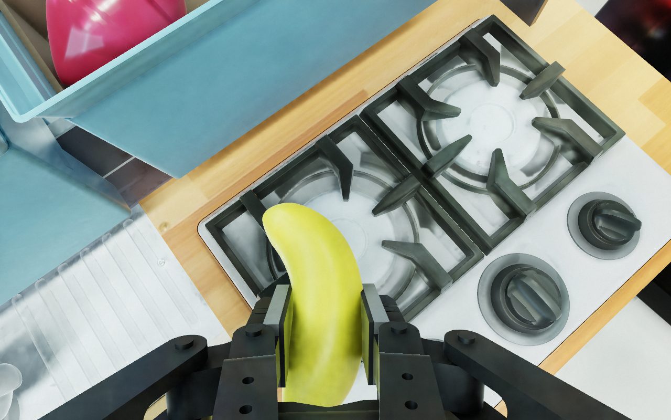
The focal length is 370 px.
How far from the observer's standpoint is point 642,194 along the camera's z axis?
26.6 cm

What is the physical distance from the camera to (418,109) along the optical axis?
0.891 ft

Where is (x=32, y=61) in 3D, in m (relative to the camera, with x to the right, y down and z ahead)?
(-0.126, -0.062, 0.154)

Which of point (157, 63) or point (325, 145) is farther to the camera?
point (325, 145)

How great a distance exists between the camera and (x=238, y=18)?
15.7 cm

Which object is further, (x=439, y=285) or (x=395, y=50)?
(x=395, y=50)

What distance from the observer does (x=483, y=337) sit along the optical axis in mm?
107

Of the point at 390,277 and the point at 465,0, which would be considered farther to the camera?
the point at 465,0

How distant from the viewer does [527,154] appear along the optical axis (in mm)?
268

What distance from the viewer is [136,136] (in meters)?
0.177

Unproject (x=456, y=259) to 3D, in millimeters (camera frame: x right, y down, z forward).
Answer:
(83, 34, 256)

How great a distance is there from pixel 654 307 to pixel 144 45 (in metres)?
1.018

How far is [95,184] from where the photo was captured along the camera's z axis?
0.203m

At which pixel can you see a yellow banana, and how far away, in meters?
(338, 285), 0.133 meters

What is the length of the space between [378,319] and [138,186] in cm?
22.3

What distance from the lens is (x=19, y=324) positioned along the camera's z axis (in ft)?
0.867

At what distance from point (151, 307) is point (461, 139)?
0.821ft

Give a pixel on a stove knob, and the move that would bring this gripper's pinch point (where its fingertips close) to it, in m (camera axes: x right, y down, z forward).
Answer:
(533, 304), offset (0.126, 0.017, 0.081)

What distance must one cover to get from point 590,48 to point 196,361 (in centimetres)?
37.7
